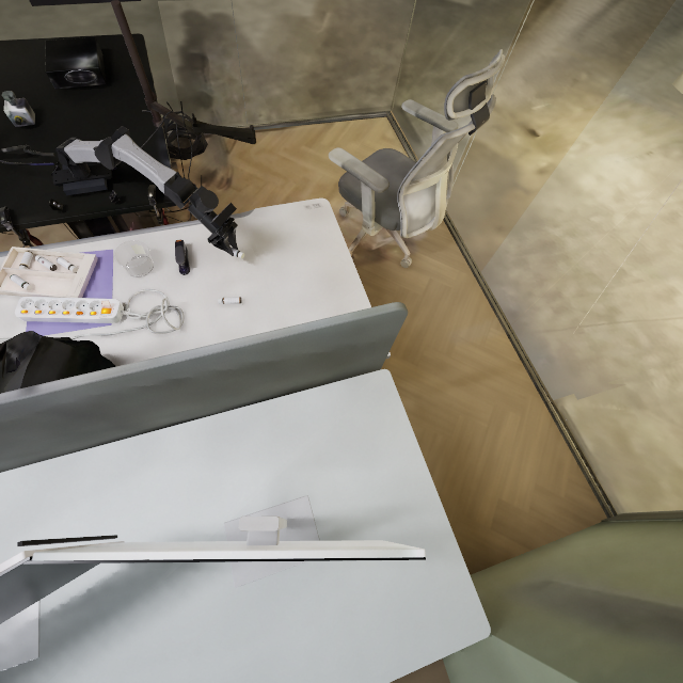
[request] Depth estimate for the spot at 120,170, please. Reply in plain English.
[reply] 1.52 m from the camera.
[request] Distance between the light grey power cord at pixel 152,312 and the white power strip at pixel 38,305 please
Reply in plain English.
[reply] Approximately 0.36 m.
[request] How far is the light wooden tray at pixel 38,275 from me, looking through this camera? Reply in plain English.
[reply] Roughly 1.32 m from the viewpoint.
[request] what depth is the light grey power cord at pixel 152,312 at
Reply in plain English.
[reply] Around 1.29 m.
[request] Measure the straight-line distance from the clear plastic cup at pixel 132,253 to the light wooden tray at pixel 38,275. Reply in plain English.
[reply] Roughly 0.31 m in a straight line.
